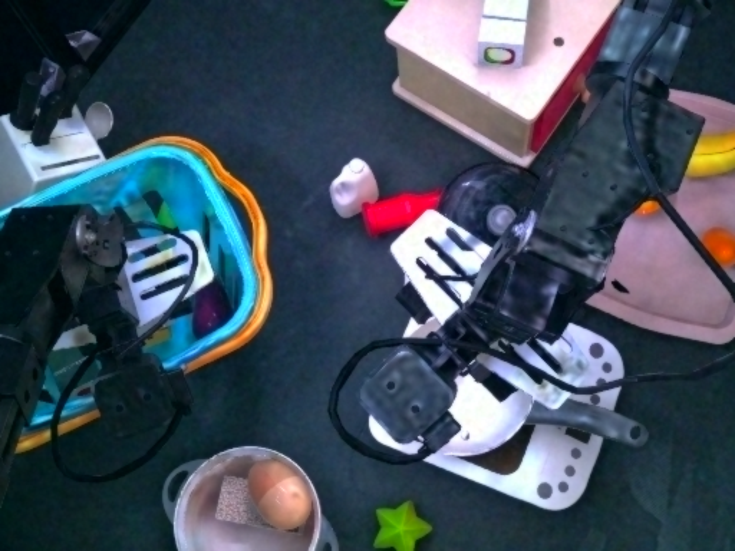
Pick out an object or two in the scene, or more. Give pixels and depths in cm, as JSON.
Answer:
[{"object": "toy food", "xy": [276, 472], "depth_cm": 83.4}, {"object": "green starfruit", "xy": [401, 533], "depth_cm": 83.4}]

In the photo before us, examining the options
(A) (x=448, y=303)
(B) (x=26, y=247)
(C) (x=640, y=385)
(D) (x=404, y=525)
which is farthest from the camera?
(C) (x=640, y=385)

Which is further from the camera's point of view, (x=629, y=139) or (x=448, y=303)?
(x=448, y=303)

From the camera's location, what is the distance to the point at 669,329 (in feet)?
2.950

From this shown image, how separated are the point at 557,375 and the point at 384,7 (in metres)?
0.484

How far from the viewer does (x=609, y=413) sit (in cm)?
82.1

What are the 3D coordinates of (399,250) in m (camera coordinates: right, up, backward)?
(0.021, 0.016, -0.686)

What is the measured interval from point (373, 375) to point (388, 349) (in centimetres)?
28.7

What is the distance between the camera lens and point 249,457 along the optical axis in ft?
2.843

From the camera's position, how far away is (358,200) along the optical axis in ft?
3.069

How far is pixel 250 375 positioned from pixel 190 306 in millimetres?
140

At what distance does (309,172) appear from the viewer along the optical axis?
3.216ft

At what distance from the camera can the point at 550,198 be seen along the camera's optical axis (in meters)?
0.567

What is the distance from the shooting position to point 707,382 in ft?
2.938

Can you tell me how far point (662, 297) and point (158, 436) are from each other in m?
0.450

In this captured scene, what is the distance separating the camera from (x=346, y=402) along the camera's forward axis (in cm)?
91.1

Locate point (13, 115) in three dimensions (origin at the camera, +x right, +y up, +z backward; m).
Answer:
(-0.288, 0.130, -0.866)

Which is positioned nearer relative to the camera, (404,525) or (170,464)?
(404,525)
